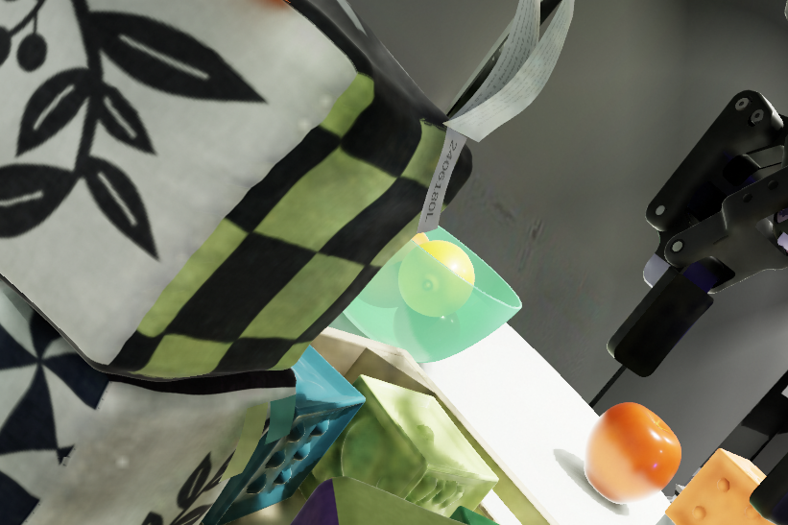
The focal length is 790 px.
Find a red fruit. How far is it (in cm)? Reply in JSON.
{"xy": [630, 443], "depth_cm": 61.0}
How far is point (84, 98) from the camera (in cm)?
13.9
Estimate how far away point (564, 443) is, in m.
0.695
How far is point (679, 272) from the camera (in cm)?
27.6
